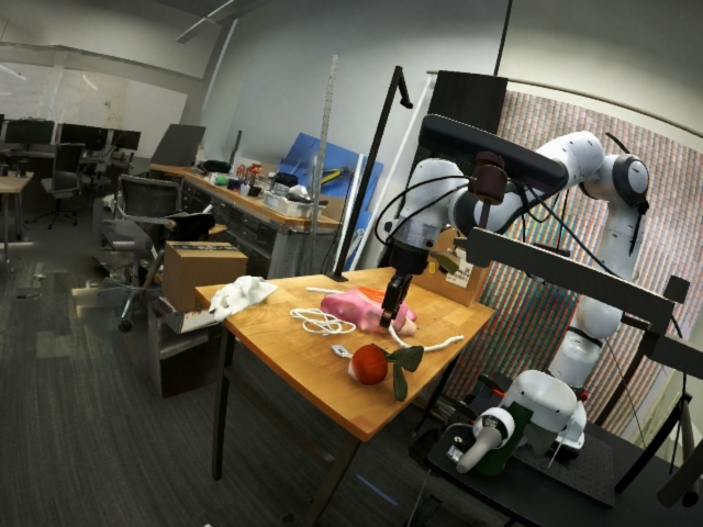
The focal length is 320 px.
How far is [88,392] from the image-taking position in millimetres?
1103

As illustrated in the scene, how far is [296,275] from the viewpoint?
1.99 m

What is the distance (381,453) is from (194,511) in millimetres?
976

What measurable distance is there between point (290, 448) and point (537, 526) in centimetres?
120.8

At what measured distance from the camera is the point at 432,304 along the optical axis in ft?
4.13

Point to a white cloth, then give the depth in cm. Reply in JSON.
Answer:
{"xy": [247, 288], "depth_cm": 78.2}

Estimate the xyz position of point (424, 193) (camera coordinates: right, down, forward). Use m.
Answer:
(0.135, -0.129, 0.562)

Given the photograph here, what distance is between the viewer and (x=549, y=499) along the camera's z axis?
463mm

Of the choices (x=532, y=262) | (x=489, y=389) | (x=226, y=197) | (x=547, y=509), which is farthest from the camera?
(x=226, y=197)

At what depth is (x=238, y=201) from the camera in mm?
2061

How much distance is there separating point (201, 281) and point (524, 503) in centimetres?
133.2

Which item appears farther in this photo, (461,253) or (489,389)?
(461,253)

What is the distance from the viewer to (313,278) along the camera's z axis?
1.15m

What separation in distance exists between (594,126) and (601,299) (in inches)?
67.30

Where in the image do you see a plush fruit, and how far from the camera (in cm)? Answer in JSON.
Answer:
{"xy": [372, 360], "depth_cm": 58.4}

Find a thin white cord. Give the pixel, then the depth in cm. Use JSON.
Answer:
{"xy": [321, 313], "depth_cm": 79.5}

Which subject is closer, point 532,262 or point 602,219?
point 532,262

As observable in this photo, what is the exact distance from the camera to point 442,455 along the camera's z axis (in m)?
0.58

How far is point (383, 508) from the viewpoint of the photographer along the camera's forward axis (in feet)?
3.60

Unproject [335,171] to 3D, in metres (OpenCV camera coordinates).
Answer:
(-0.128, -0.735, 2.451)
